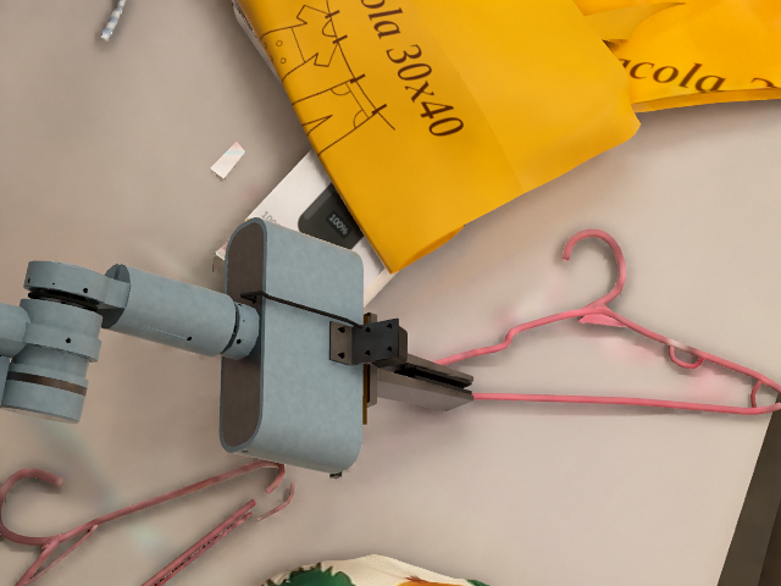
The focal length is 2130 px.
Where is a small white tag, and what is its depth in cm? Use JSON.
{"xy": [231, 156], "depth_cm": 157.5}
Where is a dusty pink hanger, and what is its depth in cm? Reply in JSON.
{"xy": [11, 480], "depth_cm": 147.8}
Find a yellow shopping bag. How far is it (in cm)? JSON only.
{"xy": [420, 158], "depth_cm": 151.8}
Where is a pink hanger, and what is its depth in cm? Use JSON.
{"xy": [596, 311], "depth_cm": 151.0}
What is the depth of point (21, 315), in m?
1.28
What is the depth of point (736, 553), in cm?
177.0
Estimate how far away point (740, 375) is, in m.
1.50
